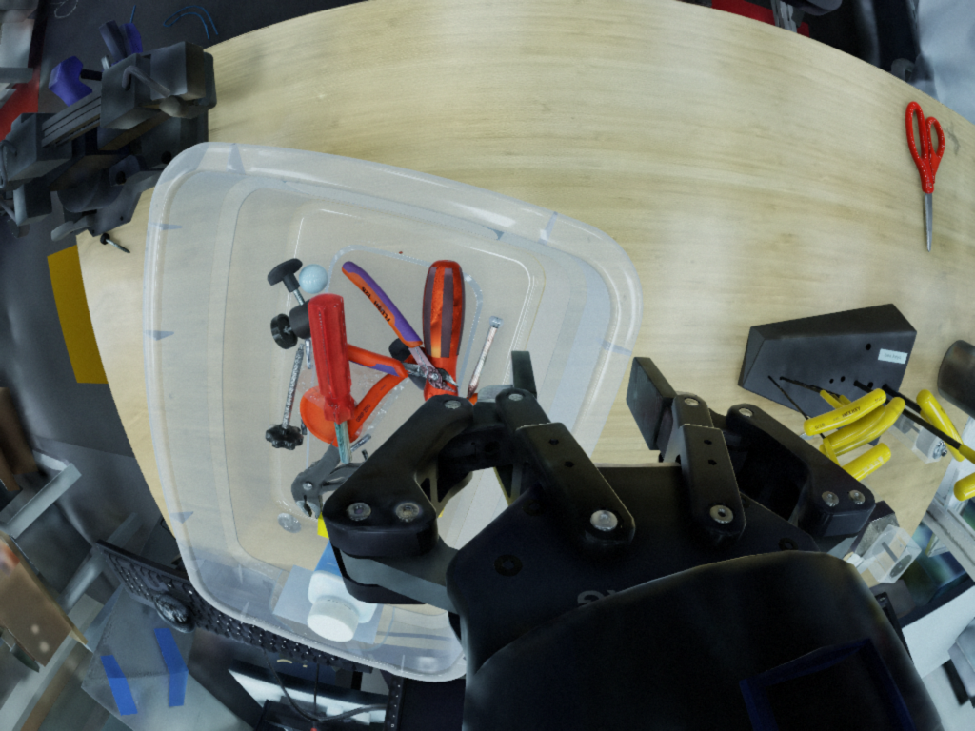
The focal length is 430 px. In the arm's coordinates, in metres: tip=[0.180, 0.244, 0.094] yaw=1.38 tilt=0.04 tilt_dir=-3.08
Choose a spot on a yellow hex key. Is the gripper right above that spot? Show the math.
Yellow hex key: pixel (885, 422)
Where the gripper would land: (552, 302)
Error right in the image ≈ 0.258 m
Error up in the image ≈ -0.046 m
Image right, in the arm's axes = (cos(yaw), sin(yaw)) = (cos(1.38), sin(1.38)) = (0.190, 0.982)
Image up, in the arm's axes = (-sin(yaw), cos(yaw)) = (-0.982, 0.190)
Move = error right × image right + error up × image up = 0.258 × (0.190, 0.982) + (-0.046) × (-0.982, 0.190) = (0.094, 0.245) m
Target = tip + move = (0.180, 0.244) + (0.094, 0.245) = (0.274, 0.489) m
Length of the move = √(0.094² + 0.245²) = 0.262 m
Lined up (within 0.02 m)? 0.262 ≥ 0.02, so no
